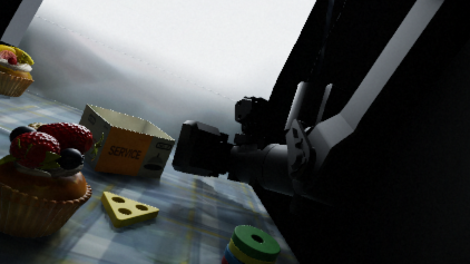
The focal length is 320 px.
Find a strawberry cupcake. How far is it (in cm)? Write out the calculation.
Location: (36, 189)
Opposite edges: (33, 128), (33, 238)
Apparent size = 238 - 128 = 110 px
Actual size ≈ 7.4 cm
Depth = focal length * actual size / apparent size = 320 * 7.4 / 110 = 21.5 cm
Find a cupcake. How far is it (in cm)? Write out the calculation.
Location: (11, 62)
Opposite edges: (5, 45), (5, 95)
Apparent size = 95 - 45 = 50 px
Actual size ≈ 7.9 cm
Depth = focal length * actual size / apparent size = 320 * 7.9 / 50 = 50.6 cm
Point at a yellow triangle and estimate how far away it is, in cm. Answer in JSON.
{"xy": [123, 206], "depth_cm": 29.1}
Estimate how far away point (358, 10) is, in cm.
86.5
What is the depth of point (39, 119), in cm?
45.5
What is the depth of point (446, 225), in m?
0.621
